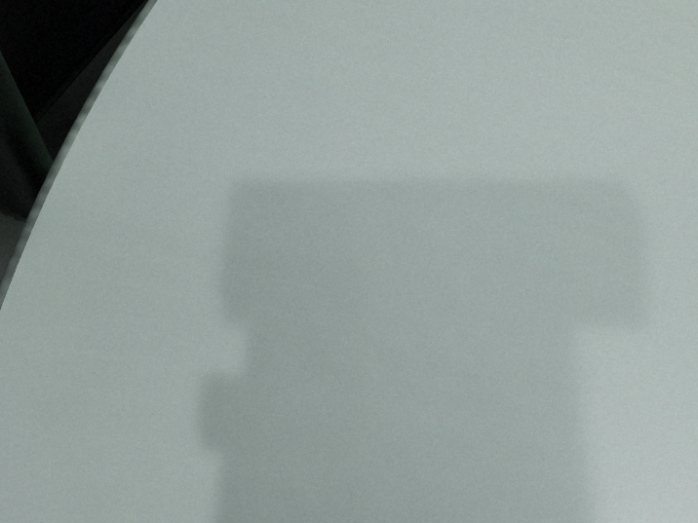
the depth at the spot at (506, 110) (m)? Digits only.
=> 0.286
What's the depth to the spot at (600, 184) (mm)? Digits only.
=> 273
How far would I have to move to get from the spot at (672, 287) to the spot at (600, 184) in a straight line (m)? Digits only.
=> 0.035
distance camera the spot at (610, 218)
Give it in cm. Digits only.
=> 26.8
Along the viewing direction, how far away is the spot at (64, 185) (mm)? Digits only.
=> 277
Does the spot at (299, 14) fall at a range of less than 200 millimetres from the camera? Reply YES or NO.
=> NO
